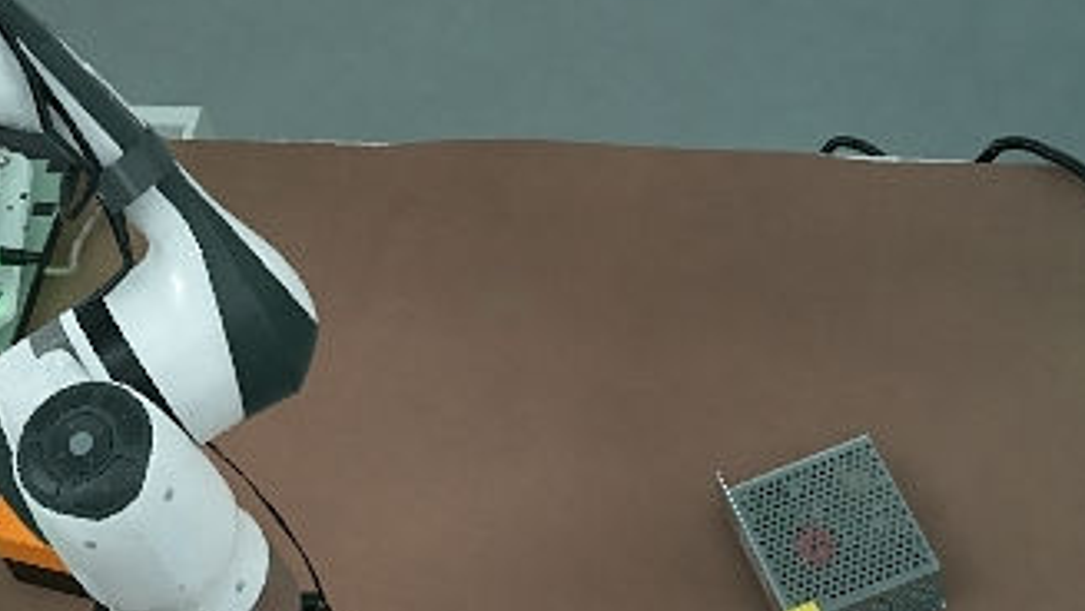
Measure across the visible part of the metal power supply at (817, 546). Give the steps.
Real size ~ 10.1 cm
Opposite edges: (758, 577), (905, 503)
Size in the image = sqrt((905 - 758)**2 + (577 - 503)**2) = 165 px
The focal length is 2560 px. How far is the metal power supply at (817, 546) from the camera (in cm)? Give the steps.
Distance = focal length * real size / size in the image = 2560 * 10.1 / 165 = 156.7 cm
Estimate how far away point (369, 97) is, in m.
2.969
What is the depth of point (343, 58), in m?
3.014
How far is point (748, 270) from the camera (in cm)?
175.6
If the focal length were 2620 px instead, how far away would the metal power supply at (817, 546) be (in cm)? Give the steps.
Distance = focal length * real size / size in the image = 2620 * 10.1 / 165 = 160.4 cm
